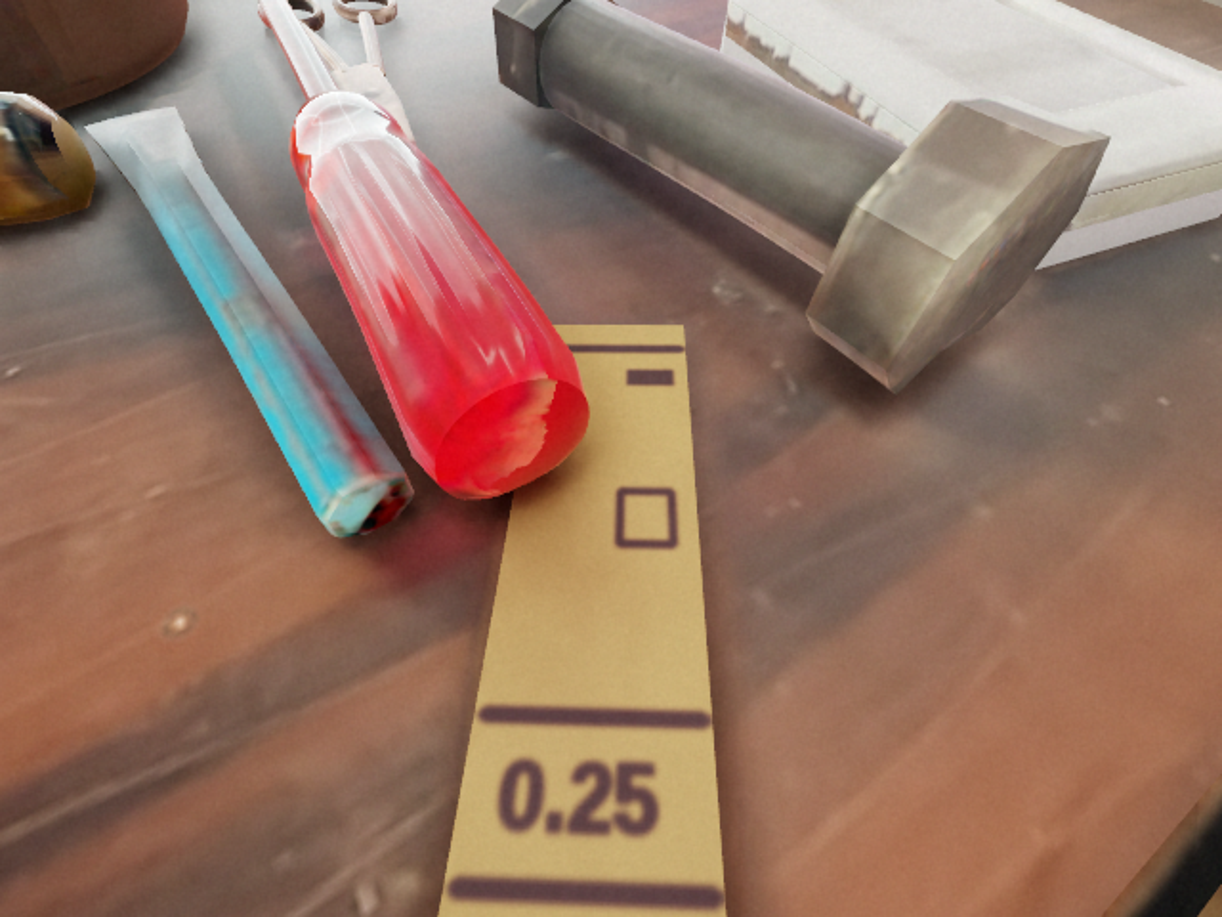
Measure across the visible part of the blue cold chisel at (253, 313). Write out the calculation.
Physical size: about 1.4 cm
Endpoints: (219, 334), (288, 293)
Apparent size = sqrt((288 - 219)^2 + (334 - 293)^2) = 80 px
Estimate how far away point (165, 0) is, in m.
0.176
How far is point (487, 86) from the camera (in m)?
0.187
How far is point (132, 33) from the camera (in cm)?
16.6
